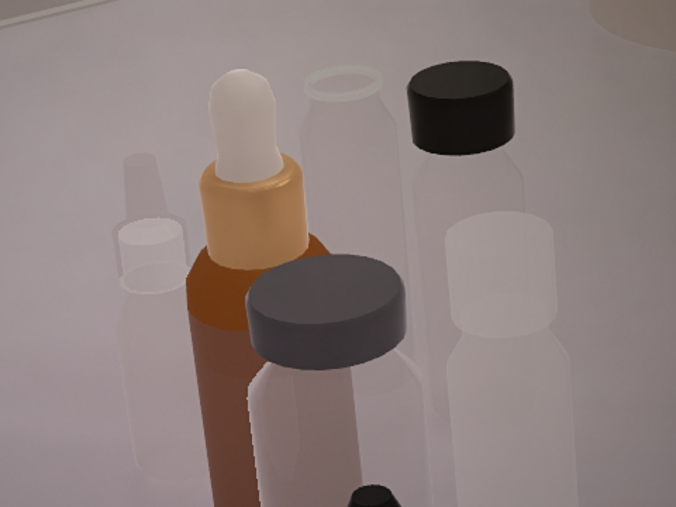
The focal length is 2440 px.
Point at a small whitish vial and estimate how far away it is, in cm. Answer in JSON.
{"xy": [506, 249], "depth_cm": 37.8}
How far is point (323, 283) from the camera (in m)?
0.391
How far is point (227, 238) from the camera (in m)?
0.418
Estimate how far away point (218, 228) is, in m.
0.418
